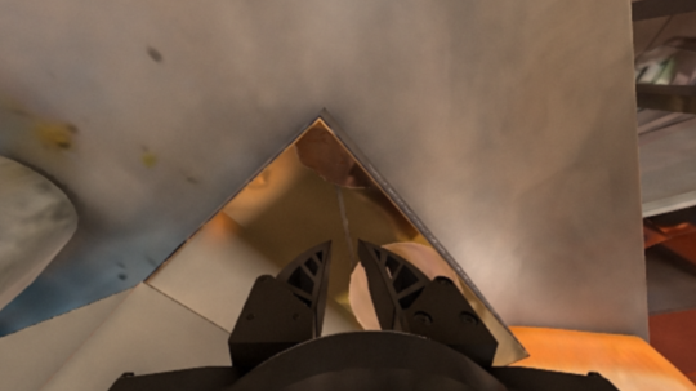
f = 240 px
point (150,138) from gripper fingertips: 14 cm
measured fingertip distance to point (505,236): 12 cm
